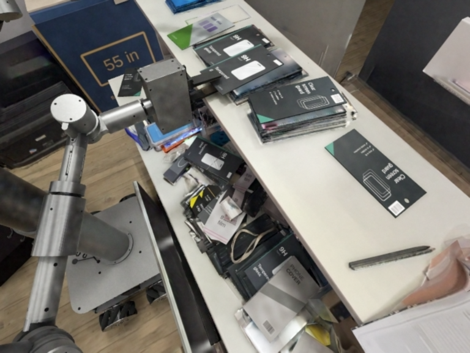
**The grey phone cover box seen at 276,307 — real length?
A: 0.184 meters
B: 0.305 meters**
A

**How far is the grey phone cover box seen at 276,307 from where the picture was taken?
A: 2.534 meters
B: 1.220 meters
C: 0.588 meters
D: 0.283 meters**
C

